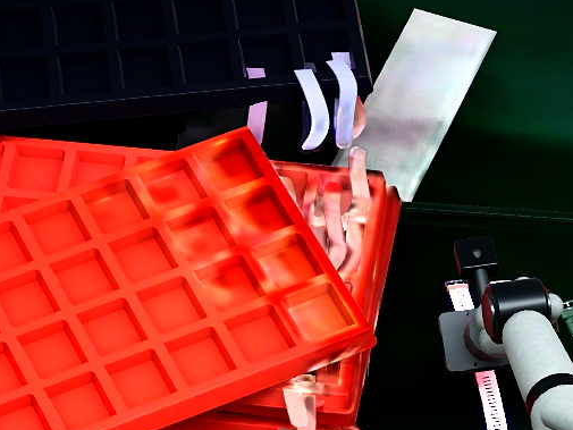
**Question:** what depth is the empty red tray at (84,283) at
Report lengths in m. Tell me briefly.
**Answer:** Looks like 3.7 m.

**Question:** I want to know how far the point at (81,107) is from the empty red tray at (84,283). Report lengths in m. Tell me briefly.
**Answer:** Somewhere around 0.2 m.

**Question:** Are the camera and the point at (140,359) separated by more than 7 m?
**Answer:** No.

